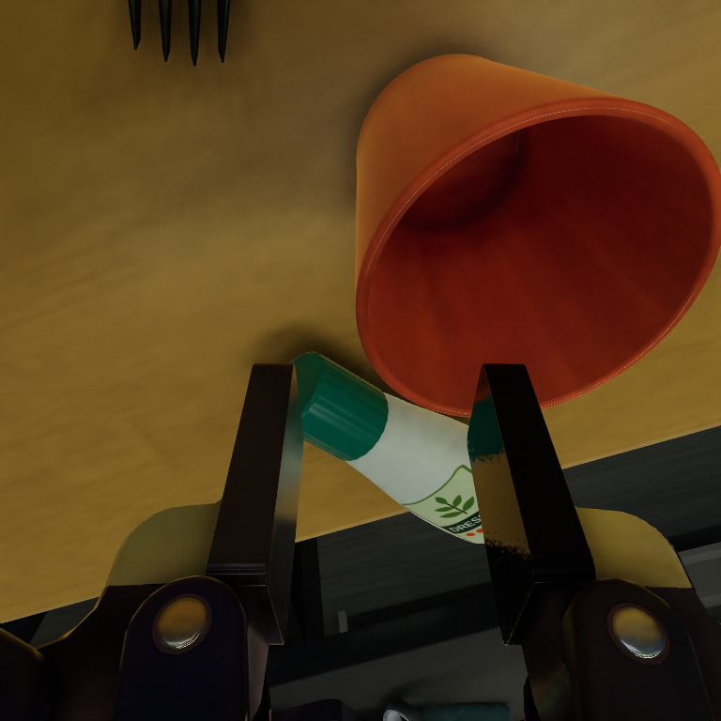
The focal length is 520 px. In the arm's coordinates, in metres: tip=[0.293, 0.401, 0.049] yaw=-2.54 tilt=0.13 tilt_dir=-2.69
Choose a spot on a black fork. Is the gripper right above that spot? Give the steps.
Black fork: at (194, 23)
Going straight down, the gripper lands at: (369, 324)
Gap right in the picture ≈ -0.034 m
Gap up in the picture ≈ 0.044 m
Picture right, in the arm's axes = (cos(yaw), sin(yaw)) = (cos(-2.54), sin(-2.54)) = (-0.824, -0.566)
Picture up, in the arm's axes = (-sin(yaw), cos(yaw)) = (0.566, -0.824)
Move = gap right × picture right + gap up × picture up = -0.034 × (-0.824, -0.566) + 0.044 × (0.566, -0.824) = (0.053, -0.017) m
Target = tip + move = (0.293, 0.401) + (0.053, -0.017) = (0.346, 0.384) m
Length of the move = √(0.053² + (-0.017)²) = 0.056 m
Lined up (within 0.02 m)? 0.056 ≥ 0.02, so no
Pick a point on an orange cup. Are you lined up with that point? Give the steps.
Orange cup: at (588, 205)
Going straight down, the gripper lands at: (369, 324)
Gap right in the picture ≈ 0.067 m
Gap up in the picture ≈ 0.004 m
Picture right, in the arm's axes = (cos(yaw), sin(yaw)) = (cos(-2.54), sin(-2.54)) = (-0.824, -0.566)
Picture up, in the arm's axes = (-sin(yaw), cos(yaw)) = (0.566, -0.824)
Move = gap right × picture right + gap up × picture up = 0.067 × (-0.824, -0.566) + 0.004 × (0.566, -0.824) = (-0.053, -0.041) m
Target = tip + move = (0.293, 0.401) + (-0.053, -0.041) = (0.240, 0.360) m
Length of the move = √((-0.053)² + (-0.041)²) = 0.067 m
Lined up (within 0.02 m)? 0.067 ≥ 0.02, so no
